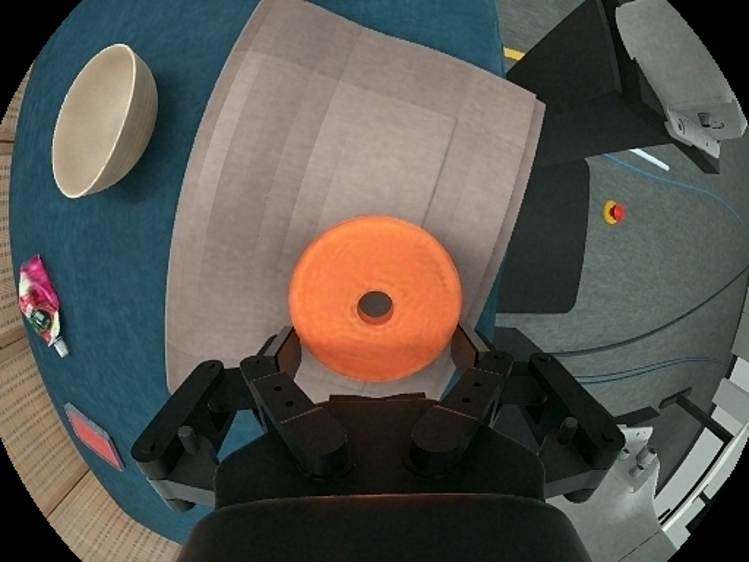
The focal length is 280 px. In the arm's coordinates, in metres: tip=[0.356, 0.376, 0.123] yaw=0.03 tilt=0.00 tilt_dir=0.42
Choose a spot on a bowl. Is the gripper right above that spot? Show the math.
Bowl: at (113, 109)
Spot straight below the gripper: (375, 316)
Offset right in the image ≈ -0.227 m
Offset up in the image ≈ 0.185 m
Image right, in the arm's axes = (cos(yaw), sin(yaw)) = (cos(0.03), sin(0.03)) = (1.000, 0.030)
Image up, in the arm's axes = (-sin(yaw), cos(yaw)) = (-0.030, 1.000)
Move = offset right * image right + offset up * image up = -0.227 * (1.000, 0.030) + 0.185 * (-0.030, 1.000) = (-0.233, 0.178) m
Goal = tip + move = (0.356, 0.376) + (-0.233, 0.178) = (0.123, 0.554) m
Distance to move = sqrt((-0.233)^2 + 0.178^2) = 0.293 m
Lined up (within 0.02 m)? 0.293 >= 0.02, so no
